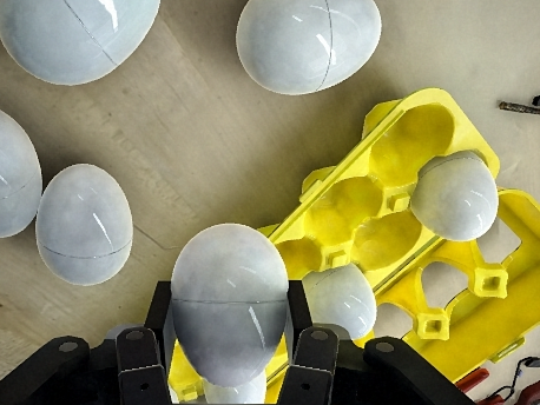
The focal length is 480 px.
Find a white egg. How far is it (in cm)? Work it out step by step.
Position in the image: (285, 41)
Edges: (237, 49), (379, 14)
Apparent size = √((379 - 237)² + (49 - 14)²) = 146 px
Real size ≈ 5.8 cm
Distance = focal length · real size / apparent size = 480 · 5.8 / 146 = 19.1 cm
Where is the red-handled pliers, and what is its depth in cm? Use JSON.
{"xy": [468, 384], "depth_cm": 52.0}
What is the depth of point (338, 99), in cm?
25.2
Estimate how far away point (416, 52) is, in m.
0.246
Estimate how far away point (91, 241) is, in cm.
21.6
